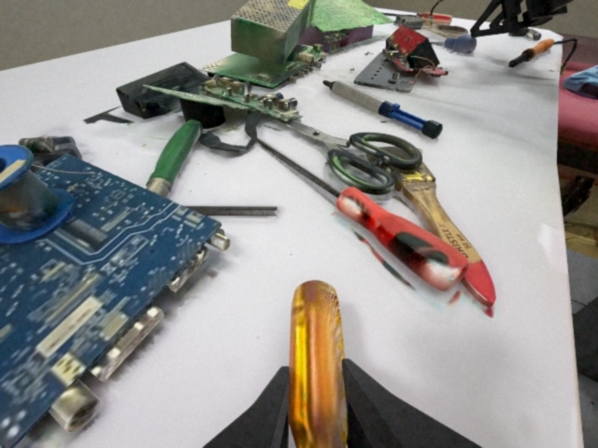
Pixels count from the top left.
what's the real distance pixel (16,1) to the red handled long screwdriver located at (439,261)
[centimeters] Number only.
138.7
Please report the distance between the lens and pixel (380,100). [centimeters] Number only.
35.0
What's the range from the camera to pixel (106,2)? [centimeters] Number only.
108.0
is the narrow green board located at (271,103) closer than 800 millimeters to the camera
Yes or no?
yes
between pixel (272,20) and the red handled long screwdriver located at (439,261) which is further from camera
pixel (272,20)
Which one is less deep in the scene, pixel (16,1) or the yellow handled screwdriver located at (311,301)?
yellow handled screwdriver located at (311,301)
